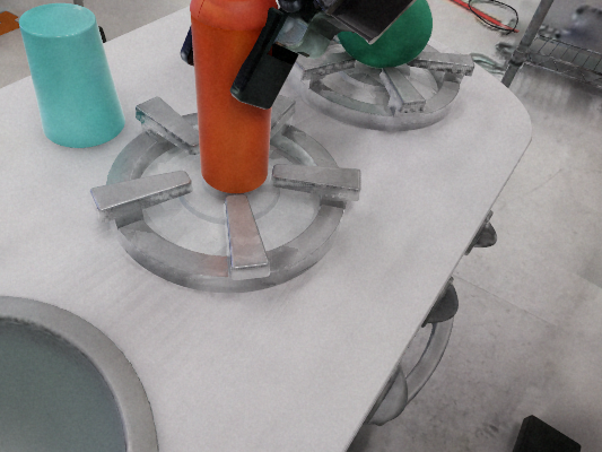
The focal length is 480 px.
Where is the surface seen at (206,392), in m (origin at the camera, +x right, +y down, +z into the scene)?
(-0.039, 0.069, 0.198)

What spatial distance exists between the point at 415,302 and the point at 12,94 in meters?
0.284

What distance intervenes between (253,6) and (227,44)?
0.017 metres

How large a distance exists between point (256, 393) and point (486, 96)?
0.966 ft

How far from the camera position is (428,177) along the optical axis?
30.5cm

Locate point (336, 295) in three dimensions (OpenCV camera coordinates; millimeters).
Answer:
(17, 34, 238)

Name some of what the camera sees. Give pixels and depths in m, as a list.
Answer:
- orange squeeze bottle (236, 136): 0.215 m
- teal cup (69, 75): 0.254 m

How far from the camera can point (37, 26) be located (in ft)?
0.802

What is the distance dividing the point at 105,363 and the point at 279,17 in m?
0.154

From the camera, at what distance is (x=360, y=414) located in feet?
0.658

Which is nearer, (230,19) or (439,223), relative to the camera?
(230,19)

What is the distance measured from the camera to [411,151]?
1.053 ft

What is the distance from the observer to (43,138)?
0.942ft

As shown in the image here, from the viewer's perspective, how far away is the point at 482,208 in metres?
0.293

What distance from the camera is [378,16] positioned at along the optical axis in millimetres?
172

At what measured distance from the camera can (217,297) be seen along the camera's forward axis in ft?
0.750

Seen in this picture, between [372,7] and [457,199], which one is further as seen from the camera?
[457,199]

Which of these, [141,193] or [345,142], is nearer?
[141,193]
